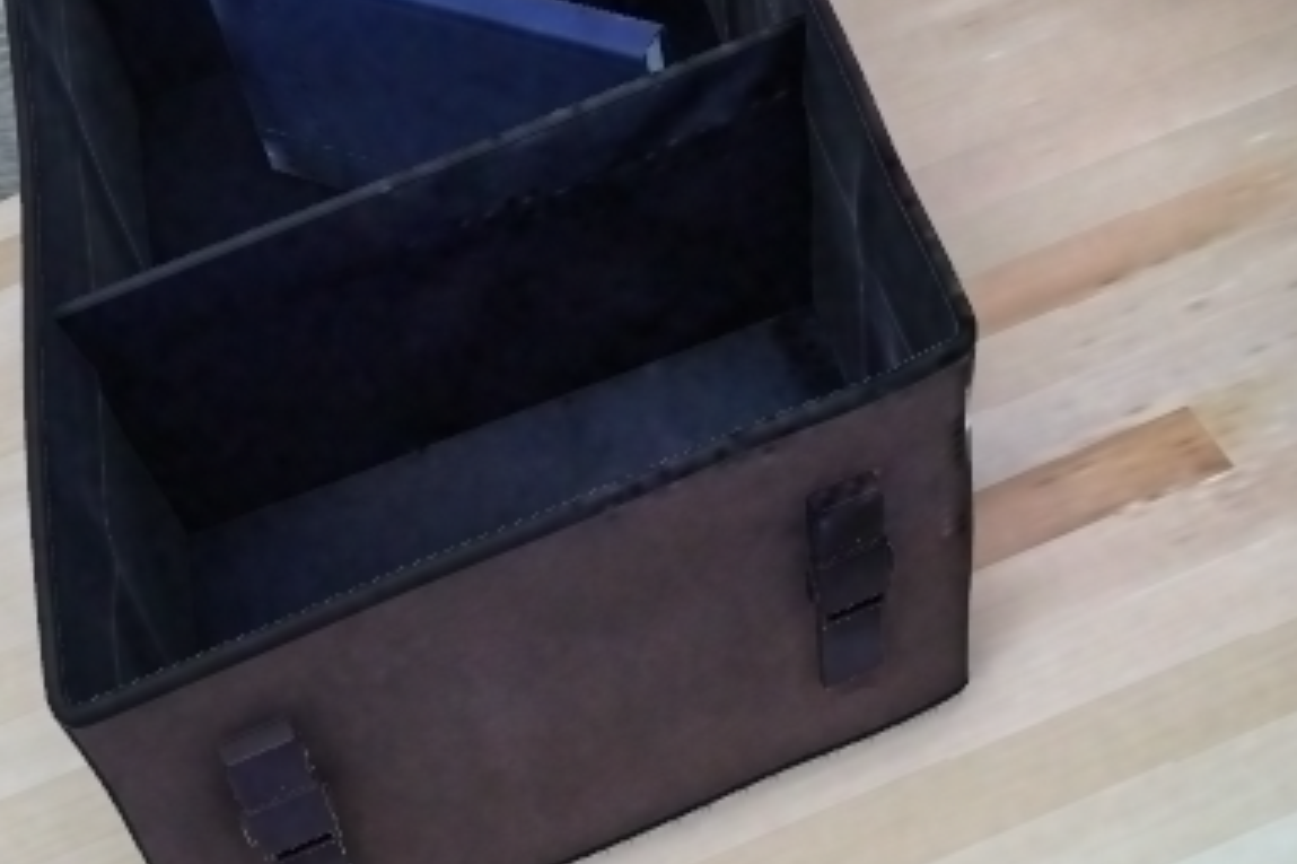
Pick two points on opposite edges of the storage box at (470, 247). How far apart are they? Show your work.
Real size ≈ 30.4 cm
Opposite edges: (24, 438), (866, 78)
Size in the image = √((866 − 24)² + (438 − 78)²) = 916 px
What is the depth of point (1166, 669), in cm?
78.8
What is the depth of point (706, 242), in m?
0.850
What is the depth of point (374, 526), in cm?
87.3
